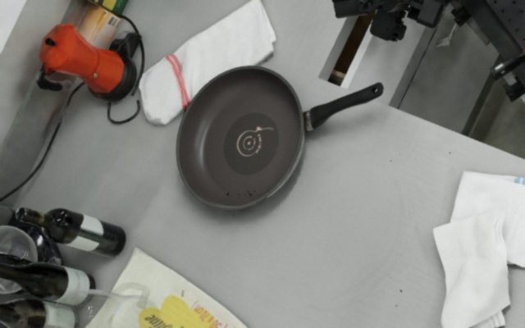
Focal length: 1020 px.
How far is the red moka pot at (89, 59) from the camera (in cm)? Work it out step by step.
Real size ≈ 19.2 cm
Edges: (39, 57), (120, 58)
Apparent size = √((120 - 39)² + (58 - 57)²) = 81 px
Depth = focal length · real size / apparent size = 1020 · 19.2 / 81 = 241.8 cm
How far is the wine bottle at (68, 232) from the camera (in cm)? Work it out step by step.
Real size ≈ 7.3 cm
Edges: (65, 245), (75, 211)
Apparent size = √((75 - 65)² + (245 - 211)²) = 35 px
Depth = focal length · real size / apparent size = 1020 · 7.3 / 35 = 212.7 cm
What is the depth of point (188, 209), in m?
2.216
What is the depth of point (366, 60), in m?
2.154
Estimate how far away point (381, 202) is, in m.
1.984
